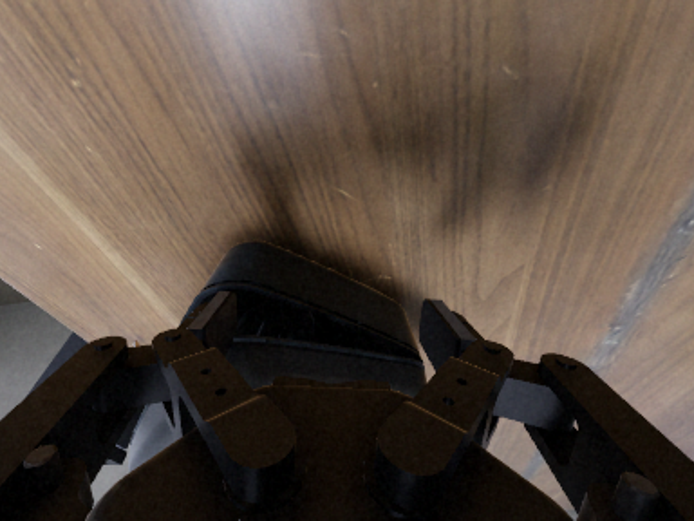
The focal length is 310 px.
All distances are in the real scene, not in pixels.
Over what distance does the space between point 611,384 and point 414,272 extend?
0.260 meters

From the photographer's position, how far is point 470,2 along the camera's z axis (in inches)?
4.80

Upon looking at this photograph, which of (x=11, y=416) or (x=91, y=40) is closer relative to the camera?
(x=11, y=416)

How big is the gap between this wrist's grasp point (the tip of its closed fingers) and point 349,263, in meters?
0.069

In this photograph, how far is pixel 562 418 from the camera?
0.319 ft

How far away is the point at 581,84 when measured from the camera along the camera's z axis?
5.64 inches

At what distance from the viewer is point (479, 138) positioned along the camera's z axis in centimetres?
15.8

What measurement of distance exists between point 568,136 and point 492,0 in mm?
72

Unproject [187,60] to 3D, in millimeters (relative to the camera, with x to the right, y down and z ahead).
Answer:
(-70, -86, 129)

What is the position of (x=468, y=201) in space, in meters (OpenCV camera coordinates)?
(0.066, -0.033, 0.183)

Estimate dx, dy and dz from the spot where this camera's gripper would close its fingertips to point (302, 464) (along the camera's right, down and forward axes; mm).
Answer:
(2, 15, -92)

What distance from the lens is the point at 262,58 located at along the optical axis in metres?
0.130

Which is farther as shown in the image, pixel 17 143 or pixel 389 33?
pixel 17 143

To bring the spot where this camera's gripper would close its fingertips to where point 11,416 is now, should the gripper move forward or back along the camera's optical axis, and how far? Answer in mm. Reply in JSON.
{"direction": "back", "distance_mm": 90}

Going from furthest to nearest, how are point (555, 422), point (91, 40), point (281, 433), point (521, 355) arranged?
point (521, 355) > point (91, 40) > point (555, 422) > point (281, 433)

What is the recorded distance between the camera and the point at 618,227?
19.7cm

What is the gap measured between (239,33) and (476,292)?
0.689ft

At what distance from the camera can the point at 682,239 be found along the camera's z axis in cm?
20.4

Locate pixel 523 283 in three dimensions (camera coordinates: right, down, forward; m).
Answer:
(0.118, 0.016, 0.230)

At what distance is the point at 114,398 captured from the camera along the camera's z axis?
8.7cm

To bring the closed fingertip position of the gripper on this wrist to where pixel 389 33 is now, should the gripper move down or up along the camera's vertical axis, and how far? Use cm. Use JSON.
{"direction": "up", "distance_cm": 11.3}

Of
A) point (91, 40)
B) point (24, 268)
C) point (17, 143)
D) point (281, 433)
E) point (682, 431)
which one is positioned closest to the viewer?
point (281, 433)

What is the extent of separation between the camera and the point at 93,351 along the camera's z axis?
0.084 meters

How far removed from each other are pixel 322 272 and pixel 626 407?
14.8 cm

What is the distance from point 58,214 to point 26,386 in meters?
1.690

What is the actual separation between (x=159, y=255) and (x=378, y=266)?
15.3 centimetres

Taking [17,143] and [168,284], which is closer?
[17,143]
